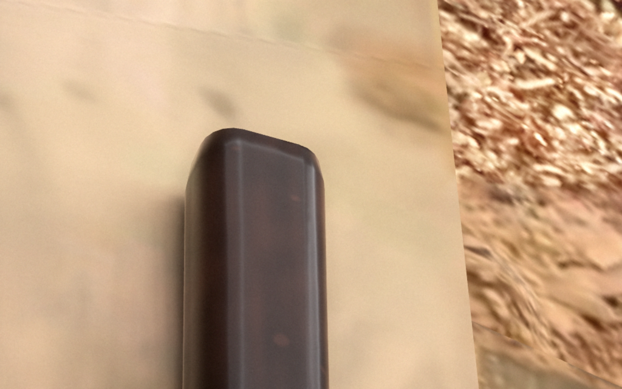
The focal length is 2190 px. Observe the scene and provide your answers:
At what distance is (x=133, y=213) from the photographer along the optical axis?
0.54m

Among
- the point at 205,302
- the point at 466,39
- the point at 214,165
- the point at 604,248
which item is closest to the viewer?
the point at 205,302

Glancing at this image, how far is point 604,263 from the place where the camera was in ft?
3.31

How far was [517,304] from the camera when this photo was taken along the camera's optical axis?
3.083ft

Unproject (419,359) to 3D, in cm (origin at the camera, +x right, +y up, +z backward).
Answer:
(2.7, -4.0, -53.6)

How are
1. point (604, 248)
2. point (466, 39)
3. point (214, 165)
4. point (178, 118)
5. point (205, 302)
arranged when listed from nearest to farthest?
point (205, 302)
point (214, 165)
point (178, 118)
point (604, 248)
point (466, 39)

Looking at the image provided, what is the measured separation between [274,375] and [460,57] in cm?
61.6

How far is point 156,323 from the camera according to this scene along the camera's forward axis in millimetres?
511

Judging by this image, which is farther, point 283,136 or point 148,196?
point 283,136

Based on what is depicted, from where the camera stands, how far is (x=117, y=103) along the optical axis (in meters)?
0.56

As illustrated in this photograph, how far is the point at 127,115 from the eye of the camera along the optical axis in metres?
0.56

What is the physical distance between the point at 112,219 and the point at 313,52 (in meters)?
0.10

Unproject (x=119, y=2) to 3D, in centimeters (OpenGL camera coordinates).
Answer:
(-5.2, 5.2, -59.3)

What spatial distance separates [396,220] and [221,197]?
0.234 feet

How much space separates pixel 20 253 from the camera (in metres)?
0.51

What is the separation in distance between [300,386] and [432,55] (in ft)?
0.58

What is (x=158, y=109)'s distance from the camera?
1.861 ft

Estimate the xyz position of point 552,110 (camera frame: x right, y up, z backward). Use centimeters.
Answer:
(11.9, 4.1, -108.0)

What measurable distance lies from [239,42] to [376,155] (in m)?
0.05

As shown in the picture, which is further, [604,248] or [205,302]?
[604,248]

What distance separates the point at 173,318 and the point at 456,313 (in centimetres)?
7.9

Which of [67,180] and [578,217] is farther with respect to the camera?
[578,217]

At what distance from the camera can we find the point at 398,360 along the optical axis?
0.53m
